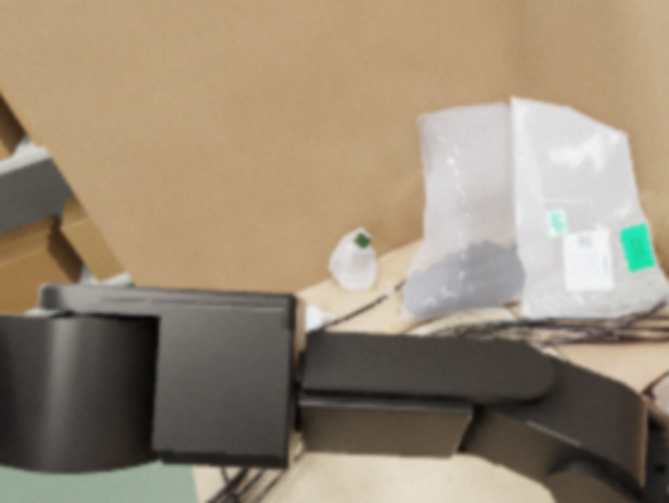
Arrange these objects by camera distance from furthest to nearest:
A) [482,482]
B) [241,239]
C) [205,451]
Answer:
[241,239] > [482,482] > [205,451]

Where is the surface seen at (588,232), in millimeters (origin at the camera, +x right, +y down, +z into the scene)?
(305, -19, 547)

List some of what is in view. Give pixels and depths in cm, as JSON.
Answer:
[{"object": "small whitish container", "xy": [345, 268], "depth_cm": 68.1}]

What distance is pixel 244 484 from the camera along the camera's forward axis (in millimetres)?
476

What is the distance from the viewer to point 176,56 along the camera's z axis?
0.52 metres

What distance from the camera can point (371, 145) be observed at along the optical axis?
65.0cm

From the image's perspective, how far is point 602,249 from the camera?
53.2 cm

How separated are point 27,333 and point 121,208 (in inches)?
12.92

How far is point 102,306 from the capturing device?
26.3 centimetres

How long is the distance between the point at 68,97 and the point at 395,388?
455mm

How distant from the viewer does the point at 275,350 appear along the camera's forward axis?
0.844 feet

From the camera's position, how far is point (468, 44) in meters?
0.64

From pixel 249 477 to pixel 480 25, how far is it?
62.6cm

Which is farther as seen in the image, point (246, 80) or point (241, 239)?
point (241, 239)

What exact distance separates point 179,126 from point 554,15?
1.576 ft

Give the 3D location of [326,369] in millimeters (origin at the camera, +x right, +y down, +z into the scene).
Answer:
(-4, 70, 262)

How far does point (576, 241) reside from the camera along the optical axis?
553 millimetres

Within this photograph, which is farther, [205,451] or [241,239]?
[241,239]
